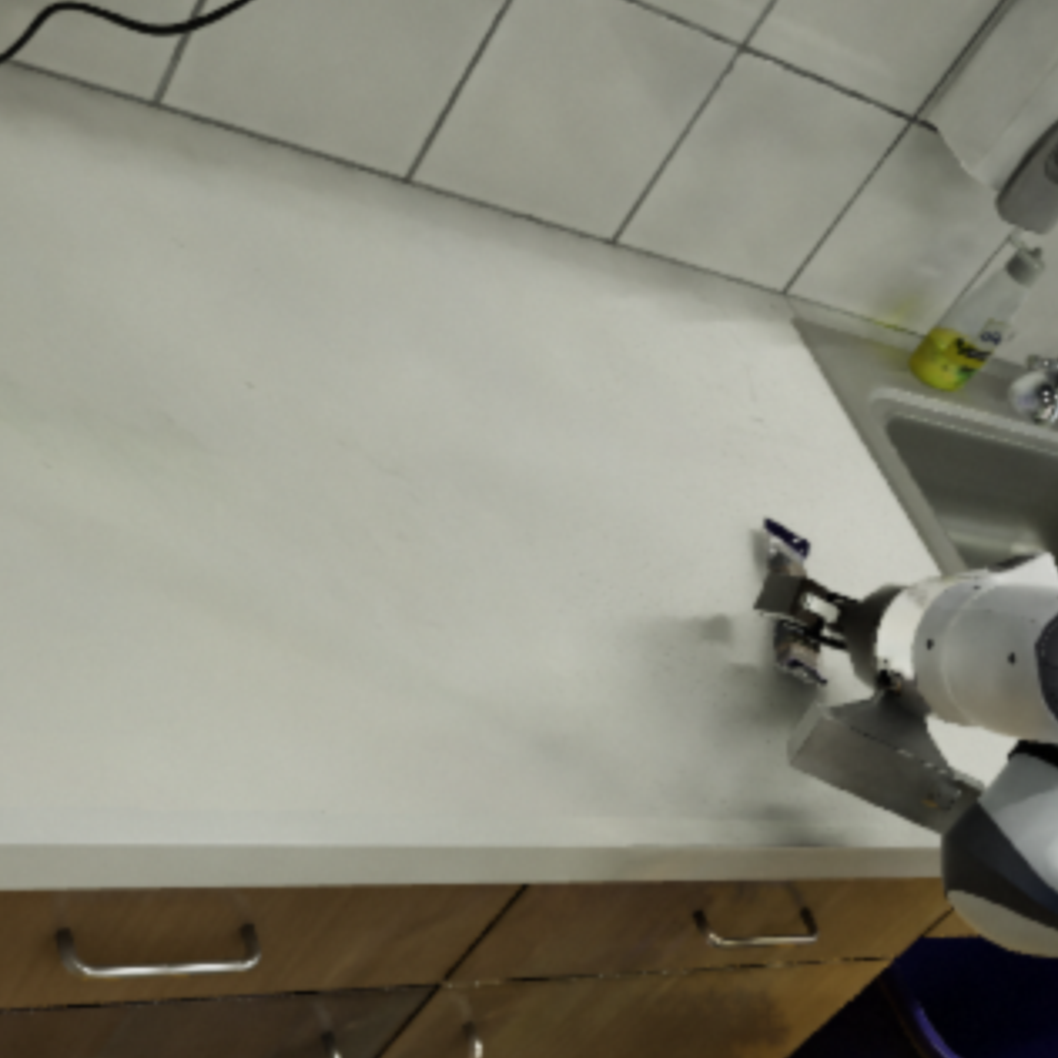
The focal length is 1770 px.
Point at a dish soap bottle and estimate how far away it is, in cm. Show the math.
Location: (989, 323)
Edges: (924, 384), (1014, 280)
Apparent size = √((1014 - 924)² + (384 - 280)²) = 138 px
Actual size ≈ 12.8 cm
Distance = focal length × actual size / apparent size = 1770 × 12.8 / 138 = 164.2 cm
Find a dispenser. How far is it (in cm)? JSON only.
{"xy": [1049, 192], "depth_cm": 150.6}
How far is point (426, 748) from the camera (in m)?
0.973
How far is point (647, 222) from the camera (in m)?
1.499
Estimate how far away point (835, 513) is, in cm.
142.8
